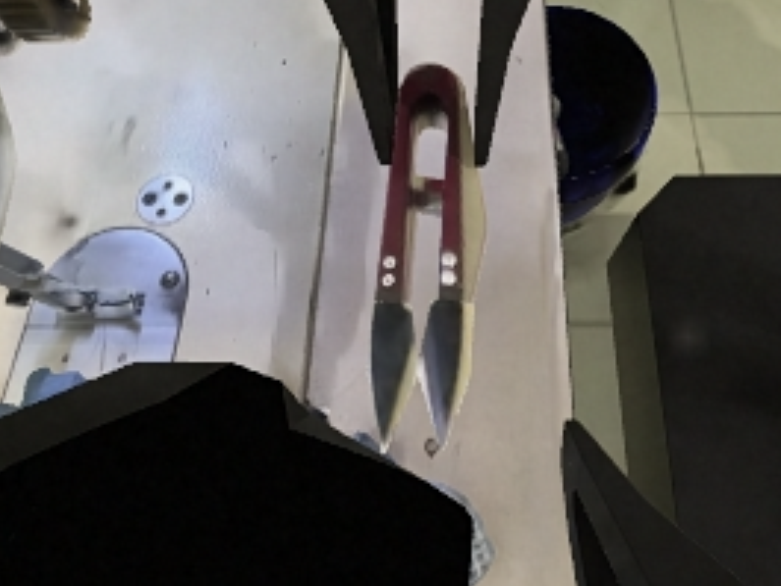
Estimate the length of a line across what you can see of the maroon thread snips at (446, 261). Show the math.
True span ≈ 2.8 cm
Opposite edges: (380, 254), (482, 266)
Span in pixels = sqrt((482 - 380)^2 + (266 - 254)^2) = 103 px
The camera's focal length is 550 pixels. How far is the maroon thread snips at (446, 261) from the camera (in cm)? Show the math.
Depth = focal length * true span / span in pixels = 550 * 2.8 / 103 = 15.0 cm
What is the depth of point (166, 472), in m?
0.02
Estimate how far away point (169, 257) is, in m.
0.24
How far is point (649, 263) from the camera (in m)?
0.76
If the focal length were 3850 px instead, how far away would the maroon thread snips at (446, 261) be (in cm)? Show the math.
Depth = focal length * true span / span in pixels = 3850 * 2.8 / 103 = 104.7 cm
